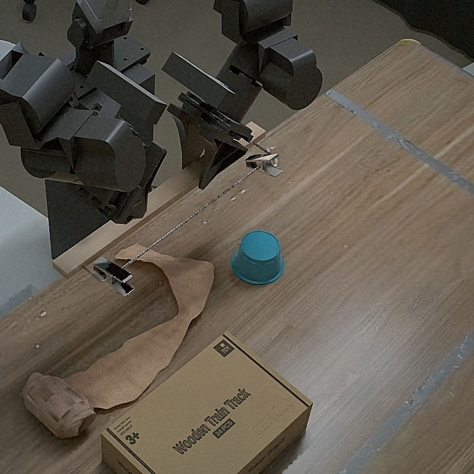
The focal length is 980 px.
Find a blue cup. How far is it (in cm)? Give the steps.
Pixel: (267, 259)
Edge pixels: (257, 230), (257, 284)
Size in pixels = 284 - 230 = 54 px
Actual size ≈ 7.7 cm
Distance = focal length * actual size / size in pixels = 980 * 7.7 / 54 = 139.7 cm
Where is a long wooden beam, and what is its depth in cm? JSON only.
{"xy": [173, 184], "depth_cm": 125.2}
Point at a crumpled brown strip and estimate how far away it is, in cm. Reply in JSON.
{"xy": [60, 408], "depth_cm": 116.1}
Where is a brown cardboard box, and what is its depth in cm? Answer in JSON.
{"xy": [190, 429], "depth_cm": 113.9}
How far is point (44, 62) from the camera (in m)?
0.968
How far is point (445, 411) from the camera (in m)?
1.258
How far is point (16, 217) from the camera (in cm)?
204.8
